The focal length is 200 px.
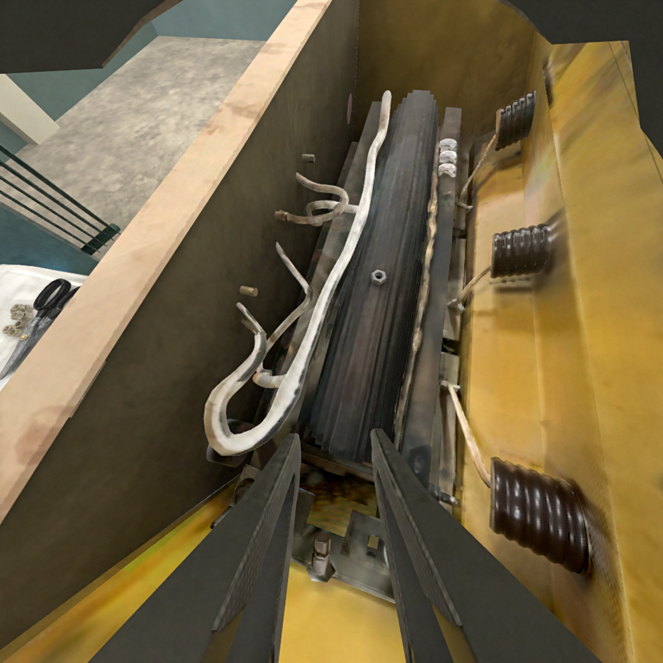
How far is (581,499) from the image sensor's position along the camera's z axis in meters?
0.17

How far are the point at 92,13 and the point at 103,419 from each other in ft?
0.61

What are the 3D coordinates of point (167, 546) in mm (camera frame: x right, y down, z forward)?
(-149, 195, 177)

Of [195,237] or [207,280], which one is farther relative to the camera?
[207,280]

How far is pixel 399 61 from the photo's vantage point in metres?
0.43

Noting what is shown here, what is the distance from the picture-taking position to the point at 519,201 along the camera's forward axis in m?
0.39

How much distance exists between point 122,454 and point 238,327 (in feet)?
0.46

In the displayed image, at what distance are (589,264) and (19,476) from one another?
1.348 feet

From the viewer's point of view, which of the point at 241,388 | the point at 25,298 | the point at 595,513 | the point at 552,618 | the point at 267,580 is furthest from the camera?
the point at 25,298

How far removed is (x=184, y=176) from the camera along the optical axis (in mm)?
153

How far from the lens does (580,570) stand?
0.16 meters

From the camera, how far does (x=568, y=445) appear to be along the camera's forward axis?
0.19 m

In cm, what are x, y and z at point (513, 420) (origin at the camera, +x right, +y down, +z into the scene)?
(25.8, 12.6, 27.7)

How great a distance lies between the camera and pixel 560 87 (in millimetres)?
265

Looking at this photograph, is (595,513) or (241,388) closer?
(595,513)

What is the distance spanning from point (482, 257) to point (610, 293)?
0.889 ft

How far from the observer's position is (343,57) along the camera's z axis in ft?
1.21
